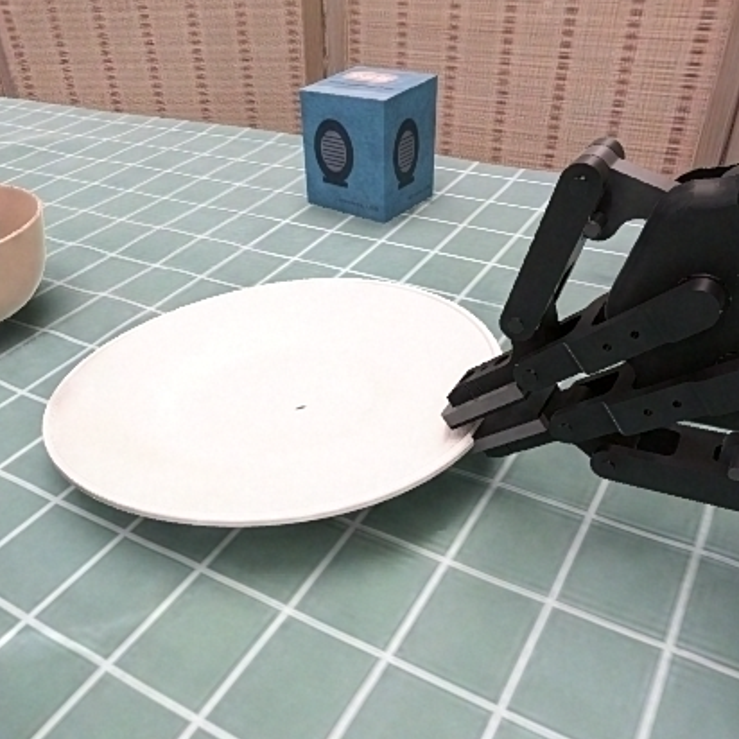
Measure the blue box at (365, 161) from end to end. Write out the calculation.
Real span ≈ 10.4 cm
Edge pixels: (363, 218), (369, 68)
Apparent span = √((369 - 363)² + (218 - 68)²) = 150 px
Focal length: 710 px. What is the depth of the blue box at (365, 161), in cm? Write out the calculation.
Distance from the camera = focal length × real span / apparent span = 710 × 10.4 / 150 = 49.2 cm
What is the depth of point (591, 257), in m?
0.445
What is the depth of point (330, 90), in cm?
47.4
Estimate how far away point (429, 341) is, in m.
0.343
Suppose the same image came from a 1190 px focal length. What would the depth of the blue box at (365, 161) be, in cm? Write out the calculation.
Distance from the camera = focal length × real span / apparent span = 1190 × 10.4 / 150 = 82.5 cm
